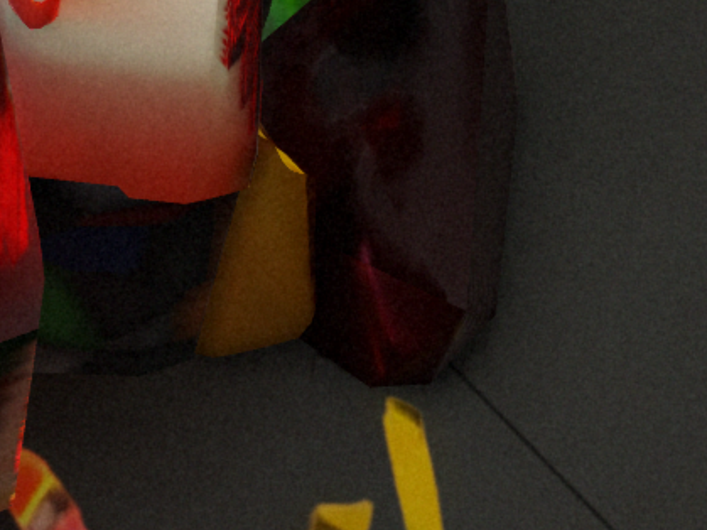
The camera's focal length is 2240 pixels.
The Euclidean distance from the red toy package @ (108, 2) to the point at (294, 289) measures 0.294 m.
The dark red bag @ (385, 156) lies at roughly 1.146 m from the camera.
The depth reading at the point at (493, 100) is 1.200 m.
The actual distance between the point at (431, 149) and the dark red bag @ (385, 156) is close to 0.024 m.
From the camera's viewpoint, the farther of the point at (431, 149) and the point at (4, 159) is the point at (431, 149).
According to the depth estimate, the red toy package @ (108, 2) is 0.877 m from the camera.
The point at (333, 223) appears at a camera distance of 1.146 m.
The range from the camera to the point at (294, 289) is 1.139 m.
